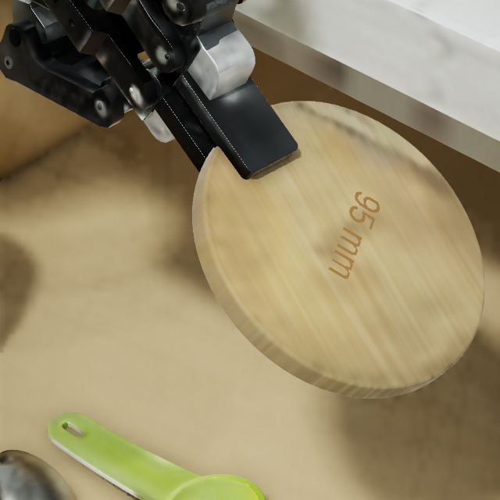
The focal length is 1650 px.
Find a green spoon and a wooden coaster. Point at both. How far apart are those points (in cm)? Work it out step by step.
Green spoon: at (122, 469), depth ~ 66.9 cm
Wooden coaster: at (360, 305), depth ~ 48.2 cm
Difference across the image ~ 11.1 cm
Depth difference = 66.9 - 48.2 = 18.7 cm
Total distance = sqrt(difference across the image**2 + depth difference**2) = sqrt(11.1**2 + 18.7**2) = 21.7 cm
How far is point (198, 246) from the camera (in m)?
0.47
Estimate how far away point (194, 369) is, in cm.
72.4
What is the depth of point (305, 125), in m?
0.51
